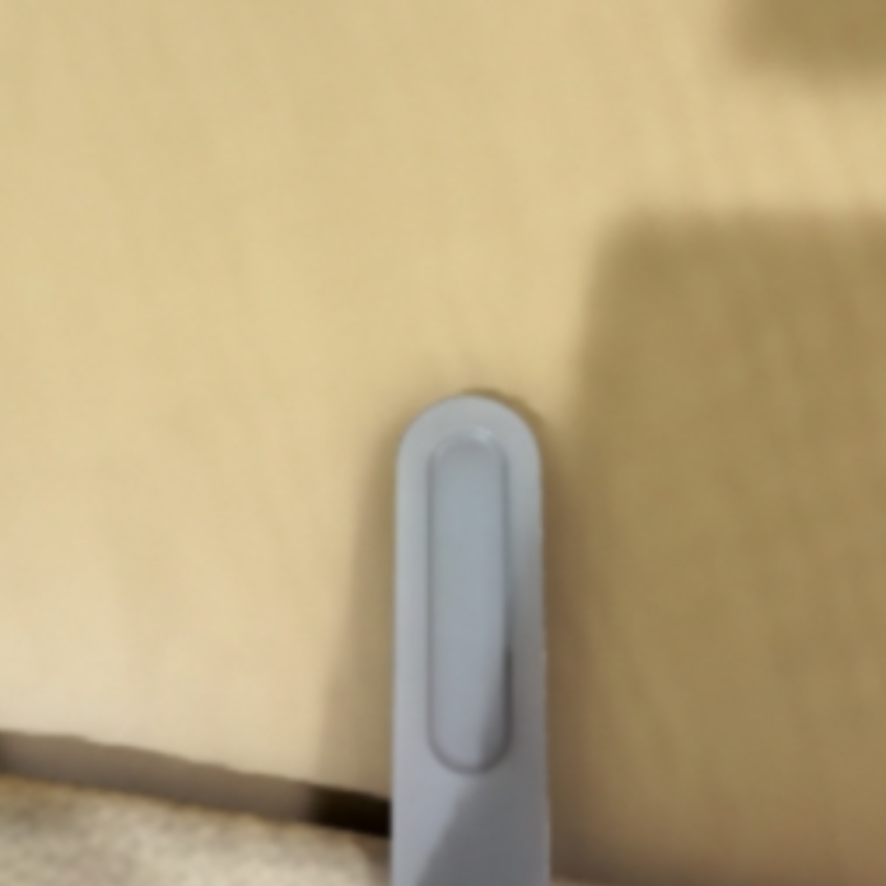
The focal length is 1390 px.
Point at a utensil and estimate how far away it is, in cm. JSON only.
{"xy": [492, 530], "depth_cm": 17.6}
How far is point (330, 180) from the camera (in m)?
0.19
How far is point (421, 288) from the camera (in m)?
0.19
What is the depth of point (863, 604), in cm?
18.1
